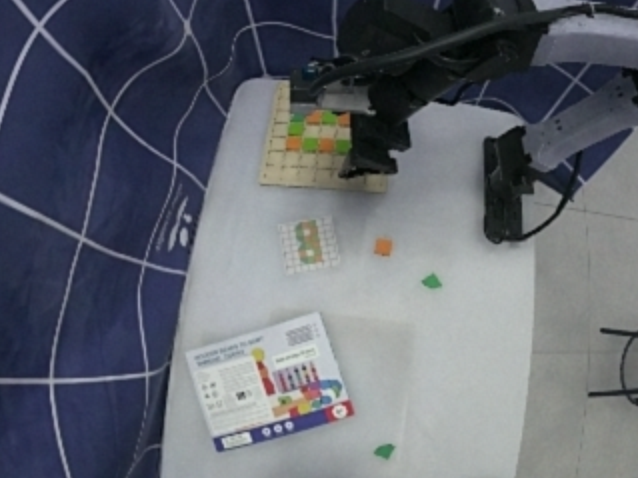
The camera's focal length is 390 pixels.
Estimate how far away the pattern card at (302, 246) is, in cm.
64.3
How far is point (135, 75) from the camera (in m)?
0.380
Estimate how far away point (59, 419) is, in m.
0.279
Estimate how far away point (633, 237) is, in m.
1.440
